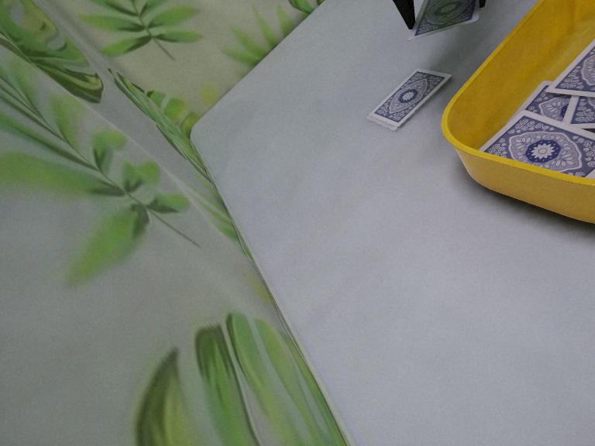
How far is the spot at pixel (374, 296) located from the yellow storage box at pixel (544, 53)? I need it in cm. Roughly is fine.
approximately 28 centimeters
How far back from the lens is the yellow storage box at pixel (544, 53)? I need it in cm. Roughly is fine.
approximately 31 centimeters
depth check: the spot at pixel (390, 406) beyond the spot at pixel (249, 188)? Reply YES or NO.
NO
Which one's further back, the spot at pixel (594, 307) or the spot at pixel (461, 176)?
the spot at pixel (461, 176)
